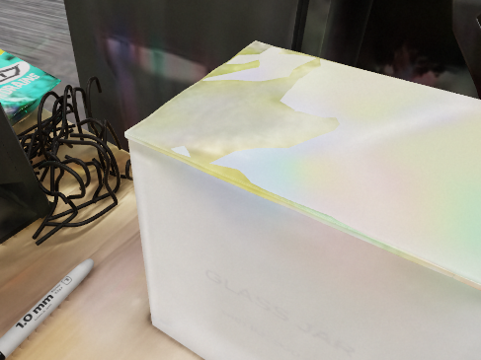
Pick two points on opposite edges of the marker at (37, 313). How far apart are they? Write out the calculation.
Physical size ≈ 8.3 cm
Endpoints: (0, 350), (92, 259)
Apparent size = √((92 − 0)² + (350 − 259)²) = 129 px
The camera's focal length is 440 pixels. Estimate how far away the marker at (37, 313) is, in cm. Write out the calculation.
Distance = focal length × physical size ÷ apparent size = 440 × 8.3 ÷ 129 = 28.3 cm
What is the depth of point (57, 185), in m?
0.370
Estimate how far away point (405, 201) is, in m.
0.152
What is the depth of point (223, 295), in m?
0.214
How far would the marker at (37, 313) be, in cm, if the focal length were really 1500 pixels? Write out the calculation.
Distance = focal length × physical size ÷ apparent size = 1500 × 8.3 ÷ 129 = 96.5 cm
